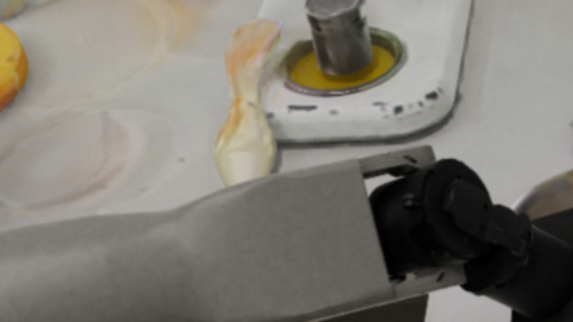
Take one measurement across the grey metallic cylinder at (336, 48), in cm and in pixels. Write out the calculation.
Actual size: about 5.7 cm
Edges: (315, 52), (371, 42)
Size in pixels = sqrt((371 - 315)^2 + (52 - 42)^2) = 57 px
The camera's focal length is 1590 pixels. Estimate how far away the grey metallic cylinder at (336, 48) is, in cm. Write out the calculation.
Distance from the camera = focal length * actual size / size in pixels = 1590 * 5.7 / 57 = 159.0 cm
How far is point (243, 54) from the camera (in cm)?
161.2
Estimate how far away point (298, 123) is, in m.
1.576
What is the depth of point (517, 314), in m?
1.107
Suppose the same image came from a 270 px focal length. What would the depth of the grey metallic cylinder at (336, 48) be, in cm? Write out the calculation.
Distance from the camera = focal length * actual size / size in pixels = 270 * 5.7 / 57 = 27.0 cm
